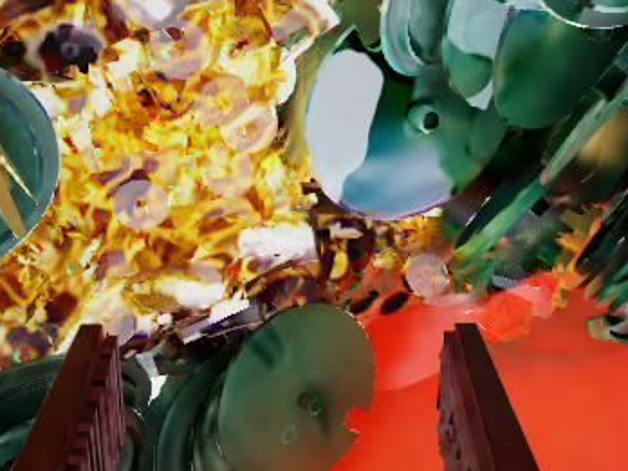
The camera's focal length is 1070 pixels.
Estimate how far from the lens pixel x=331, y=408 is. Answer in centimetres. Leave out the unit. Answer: 42.7
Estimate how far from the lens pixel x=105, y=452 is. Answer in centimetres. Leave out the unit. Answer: 17.3
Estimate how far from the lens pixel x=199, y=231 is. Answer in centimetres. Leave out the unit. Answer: 35.5
